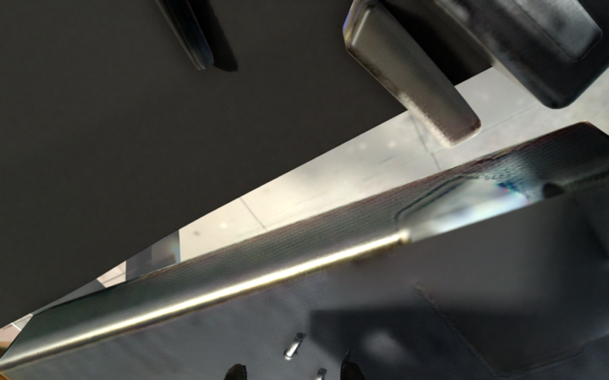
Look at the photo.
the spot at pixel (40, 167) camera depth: 13.2 cm.
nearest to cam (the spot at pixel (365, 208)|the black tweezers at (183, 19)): The black tweezers at (183, 19).
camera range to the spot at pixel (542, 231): 10.5 cm.
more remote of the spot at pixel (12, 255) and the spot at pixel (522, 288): The spot at pixel (12, 255).
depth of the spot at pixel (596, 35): 7.2 cm.
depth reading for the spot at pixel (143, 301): 13.7 cm.
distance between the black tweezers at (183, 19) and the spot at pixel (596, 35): 8.6 cm.
